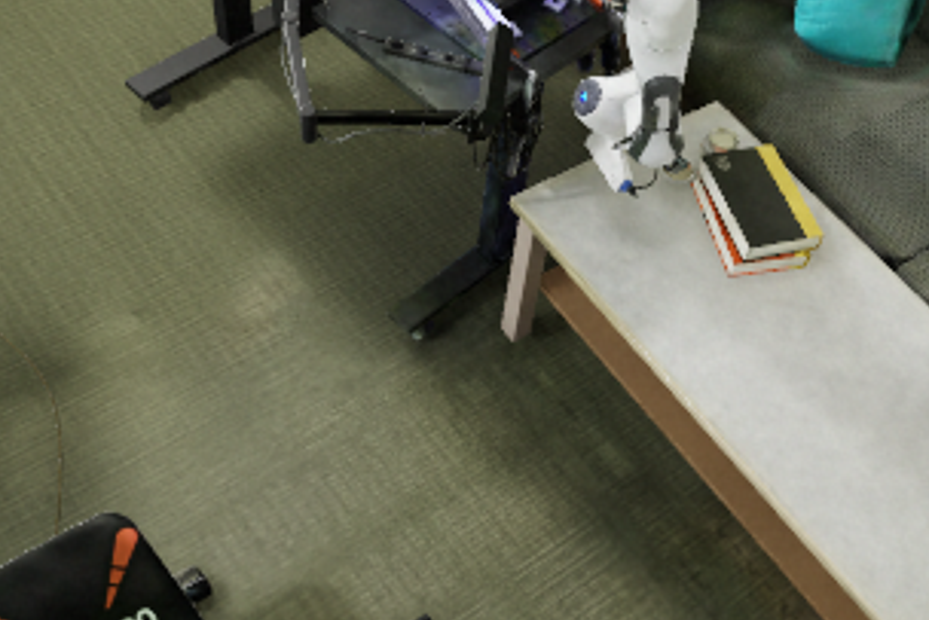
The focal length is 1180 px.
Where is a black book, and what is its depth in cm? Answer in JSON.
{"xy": [738, 178], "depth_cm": 229.6}
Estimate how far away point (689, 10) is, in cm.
175.6
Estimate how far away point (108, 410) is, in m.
2.42
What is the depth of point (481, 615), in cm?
228.2
